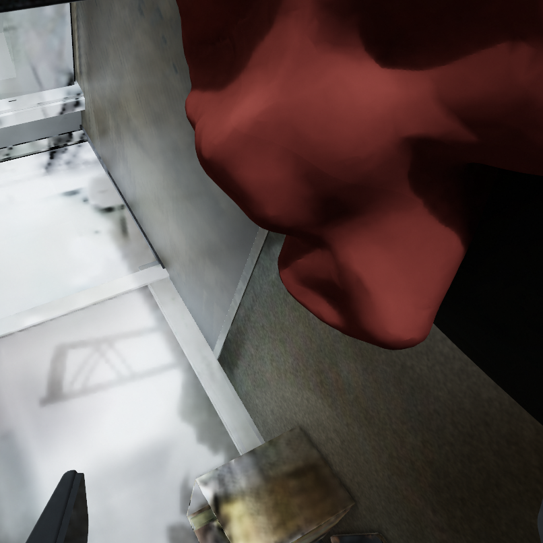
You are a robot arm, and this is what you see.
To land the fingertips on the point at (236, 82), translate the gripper 1.0 centimeters left, 5.9 centimeters up and 7.0 centimeters forward.
